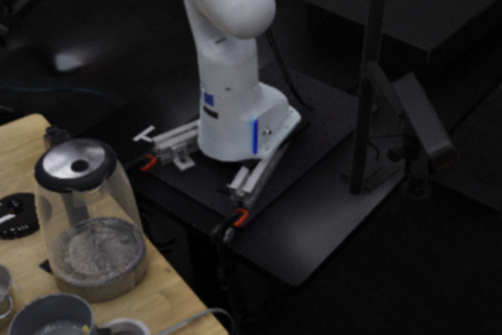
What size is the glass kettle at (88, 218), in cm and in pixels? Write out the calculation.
Real size ≈ 27.5 cm
Edge pixels: (67, 131), (109, 301)
Apparent size = √((109 − 67)² + (301 − 131)²) = 175 px
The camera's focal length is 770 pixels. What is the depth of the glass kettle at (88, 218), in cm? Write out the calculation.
Distance from the camera = focal length × real size / apparent size = 770 × 27.5 / 175 = 121.0 cm
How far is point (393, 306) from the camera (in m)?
2.206
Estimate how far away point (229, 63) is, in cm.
138.3
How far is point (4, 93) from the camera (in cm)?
314.9
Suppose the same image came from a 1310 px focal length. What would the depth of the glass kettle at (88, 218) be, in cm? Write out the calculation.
Distance from the camera = focal length × real size / apparent size = 1310 × 27.5 / 175 = 205.9 cm
